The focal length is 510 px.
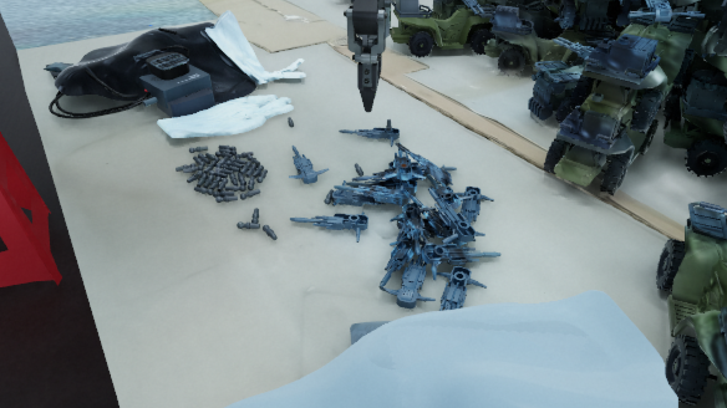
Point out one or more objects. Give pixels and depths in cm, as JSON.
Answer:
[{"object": "white glove", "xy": [243, 55], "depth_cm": 80.3}, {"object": "torn tan cardboard", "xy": [283, 27], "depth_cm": 103.4}, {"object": "green toy vehicle", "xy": [466, 26], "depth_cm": 89.7}]

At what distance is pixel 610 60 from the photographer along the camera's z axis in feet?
1.558

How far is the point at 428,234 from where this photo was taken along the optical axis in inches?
19.55

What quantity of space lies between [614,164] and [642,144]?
0.346ft

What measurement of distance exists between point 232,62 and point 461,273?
21.47 inches

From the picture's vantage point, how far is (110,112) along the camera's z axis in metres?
0.678

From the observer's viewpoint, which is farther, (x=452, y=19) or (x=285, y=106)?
(x=452, y=19)

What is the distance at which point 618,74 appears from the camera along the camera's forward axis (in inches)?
18.77

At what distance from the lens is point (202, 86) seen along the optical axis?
726 millimetres

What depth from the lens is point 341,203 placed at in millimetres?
543

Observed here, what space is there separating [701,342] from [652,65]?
0.902 ft

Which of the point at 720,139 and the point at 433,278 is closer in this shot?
the point at 433,278

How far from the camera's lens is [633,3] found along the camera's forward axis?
72.5cm

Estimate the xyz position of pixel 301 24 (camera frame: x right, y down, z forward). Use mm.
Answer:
(-128, -373, 1054)

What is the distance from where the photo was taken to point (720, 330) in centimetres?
32.3

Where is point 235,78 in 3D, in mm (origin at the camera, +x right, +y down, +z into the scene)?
(-197, -193, 789)

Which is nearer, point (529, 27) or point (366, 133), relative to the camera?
point (366, 133)

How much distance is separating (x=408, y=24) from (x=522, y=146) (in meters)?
0.353
